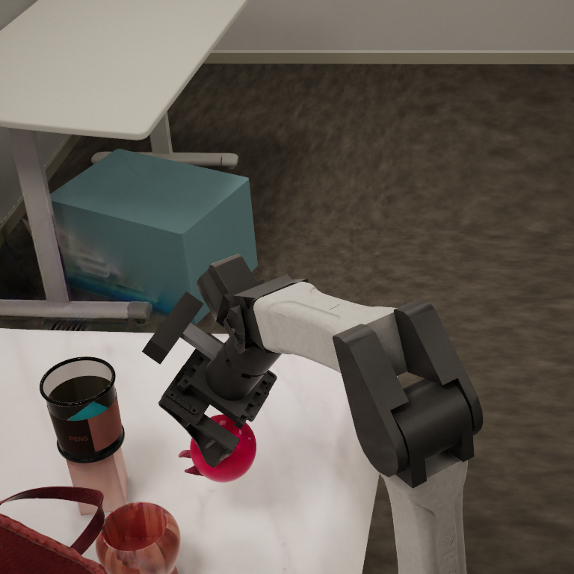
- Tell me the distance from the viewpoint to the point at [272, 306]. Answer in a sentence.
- The point at [272, 306] lies at roughly 1.04 m from the camera.
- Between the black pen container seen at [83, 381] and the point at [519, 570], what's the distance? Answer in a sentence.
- A straight line from the black pen container seen at [83, 381] to the point at [519, 570] would be 1.18 m long.
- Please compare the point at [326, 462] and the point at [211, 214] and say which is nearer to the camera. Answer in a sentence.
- When the point at [326, 462] and the point at [211, 214] are compared by distance to the camera, the closer is the point at [326, 462].
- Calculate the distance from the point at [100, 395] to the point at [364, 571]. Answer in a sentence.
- The Euclidean distance from the point at [100, 395] to the point at [364, 571] measures 1.10 m.
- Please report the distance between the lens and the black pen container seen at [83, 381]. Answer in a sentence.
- Judging by eye, the black pen container seen at [83, 381] is 1.34 m from the camera.
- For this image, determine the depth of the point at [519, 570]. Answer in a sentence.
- The distance from the camera to the point at [519, 570] is 2.16 m.
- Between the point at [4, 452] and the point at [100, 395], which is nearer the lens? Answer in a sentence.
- Comparing how far the point at [100, 395] and the point at [4, 452] are from the camera, the nearer is the point at [100, 395].
